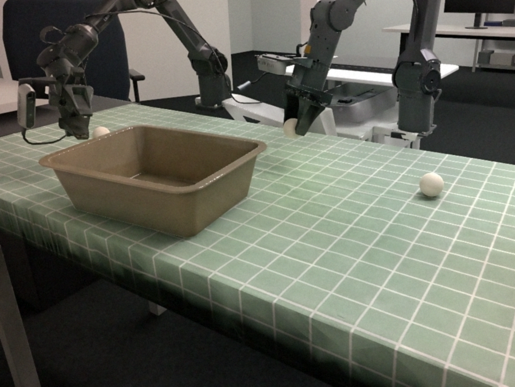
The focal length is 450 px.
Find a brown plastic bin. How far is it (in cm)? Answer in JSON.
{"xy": [161, 187], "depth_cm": 59.1}
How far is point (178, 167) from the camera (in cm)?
83.9
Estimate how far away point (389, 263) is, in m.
0.583
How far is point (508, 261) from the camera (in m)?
0.582
